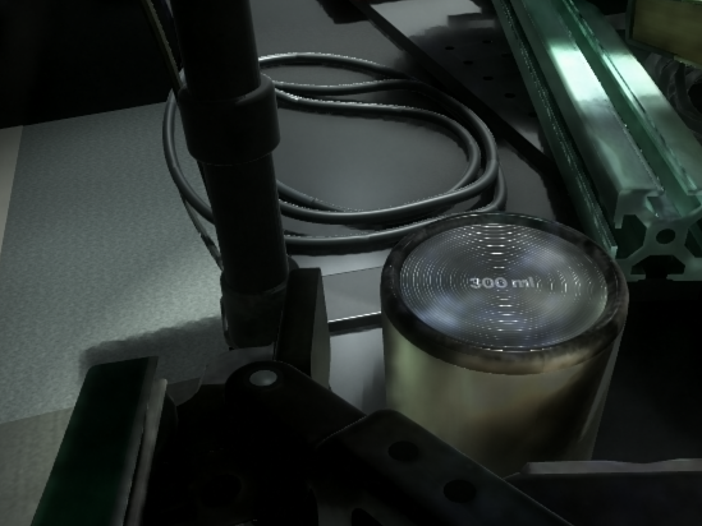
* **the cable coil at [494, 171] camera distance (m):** 0.350
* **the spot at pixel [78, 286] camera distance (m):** 1.927
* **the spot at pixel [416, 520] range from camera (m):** 0.082
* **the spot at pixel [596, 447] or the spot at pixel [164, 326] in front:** spot at pixel [596, 447]
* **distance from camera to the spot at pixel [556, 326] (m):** 0.182
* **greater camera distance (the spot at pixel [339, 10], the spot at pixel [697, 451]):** spot at pixel [339, 10]
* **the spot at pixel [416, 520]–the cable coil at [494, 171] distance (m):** 0.283
